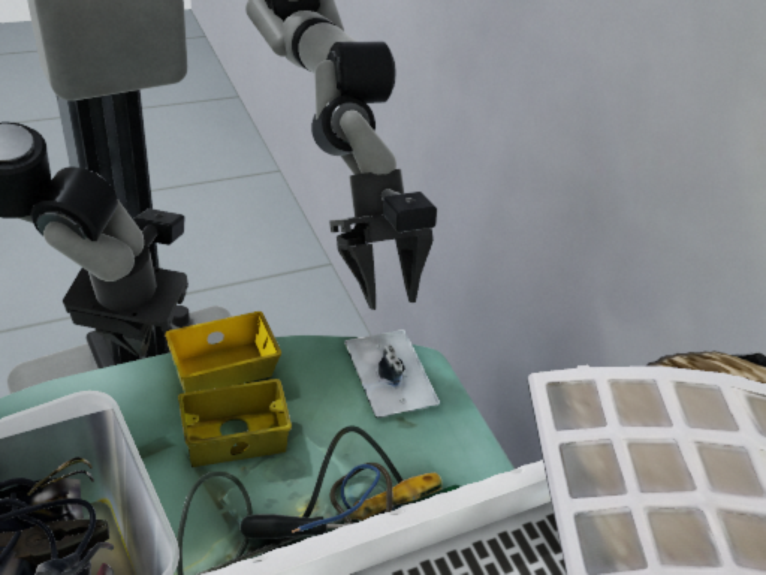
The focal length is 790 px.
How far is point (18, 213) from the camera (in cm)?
66.3
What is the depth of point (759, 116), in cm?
80.9
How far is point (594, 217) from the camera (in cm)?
108.8
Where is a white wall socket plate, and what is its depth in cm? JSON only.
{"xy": [391, 372], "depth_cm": 90.2}
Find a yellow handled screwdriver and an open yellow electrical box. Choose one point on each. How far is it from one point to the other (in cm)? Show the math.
Yellow handled screwdriver: at (404, 488), depth ≈ 78.5 cm
Open yellow electrical box: at (265, 439), depth ≈ 80.0 cm
Gap across the image ≈ 14.9 cm
Depth gap = 80.0 − 78.5 = 1.5 cm
Distance = √(gap across the image² + depth gap²) = √(14.9² + 1.5²) = 15.0 cm
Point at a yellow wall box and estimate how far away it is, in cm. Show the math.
Position in the image: (243, 352)
Edges: (175, 363), (276, 341)
Size in the image = √((276 − 175)² + (363 − 341)²) = 103 px
Actual size ≈ 11.2 cm
Distance from the camera = focal length × actual size / size in the image = 790 × 11.2 / 103 = 85.9 cm
